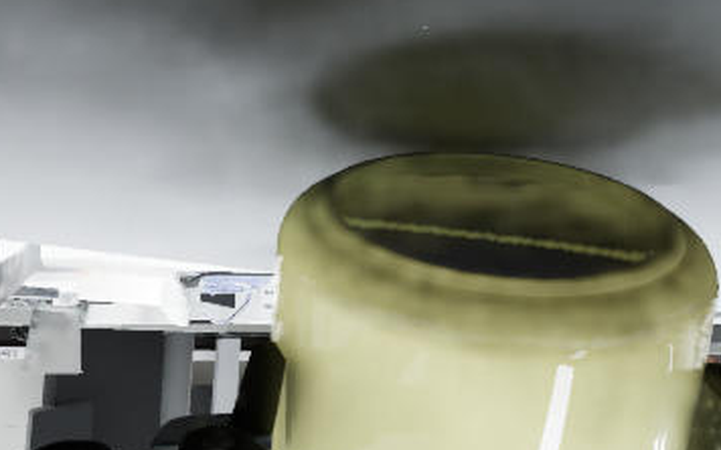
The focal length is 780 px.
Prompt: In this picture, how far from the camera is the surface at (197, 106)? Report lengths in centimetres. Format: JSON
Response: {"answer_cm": 16.0}

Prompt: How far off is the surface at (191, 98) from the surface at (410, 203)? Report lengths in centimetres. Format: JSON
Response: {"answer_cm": 4.9}

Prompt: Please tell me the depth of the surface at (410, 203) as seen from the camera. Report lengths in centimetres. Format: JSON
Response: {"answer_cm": 16.0}

